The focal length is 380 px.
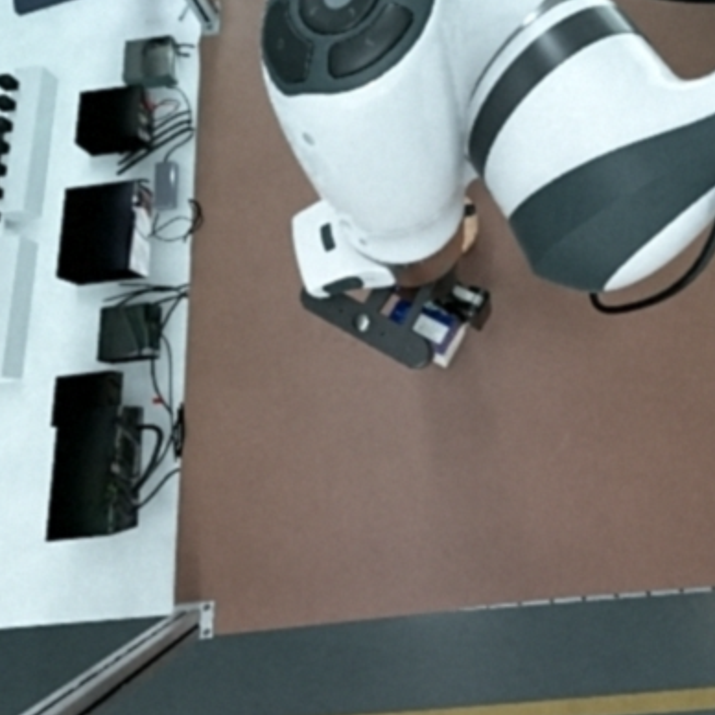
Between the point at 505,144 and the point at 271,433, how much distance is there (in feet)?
2.012

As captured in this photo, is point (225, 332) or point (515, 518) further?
point (225, 332)

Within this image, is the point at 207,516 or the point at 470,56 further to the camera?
the point at 207,516

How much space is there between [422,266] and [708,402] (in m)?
0.596

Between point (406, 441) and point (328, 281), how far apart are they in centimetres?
41.3

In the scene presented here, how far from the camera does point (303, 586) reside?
2.090 ft

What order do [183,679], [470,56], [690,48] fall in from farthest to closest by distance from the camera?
[183,679], [690,48], [470,56]

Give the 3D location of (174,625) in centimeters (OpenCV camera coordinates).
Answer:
(-24.1, 38.0, 62.3)

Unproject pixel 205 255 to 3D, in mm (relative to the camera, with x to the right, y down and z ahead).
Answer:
(-264, -197, 794)

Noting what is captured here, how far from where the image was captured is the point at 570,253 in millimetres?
150

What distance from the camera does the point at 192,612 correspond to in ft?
2.159

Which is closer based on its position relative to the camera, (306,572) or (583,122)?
(583,122)

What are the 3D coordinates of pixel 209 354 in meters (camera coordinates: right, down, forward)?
(-0.243, -0.008, 0.754)

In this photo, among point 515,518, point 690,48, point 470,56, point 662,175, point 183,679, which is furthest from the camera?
point 183,679

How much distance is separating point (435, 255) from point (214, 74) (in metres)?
0.883

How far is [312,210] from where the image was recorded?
0.965 ft

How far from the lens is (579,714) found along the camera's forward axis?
1.075m

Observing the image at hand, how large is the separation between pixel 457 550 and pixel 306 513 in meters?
0.251

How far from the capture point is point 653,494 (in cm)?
50.6

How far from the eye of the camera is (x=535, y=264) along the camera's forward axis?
17.2cm

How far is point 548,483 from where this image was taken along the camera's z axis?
554 mm

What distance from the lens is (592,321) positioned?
0.573 metres

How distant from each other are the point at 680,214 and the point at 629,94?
52 millimetres
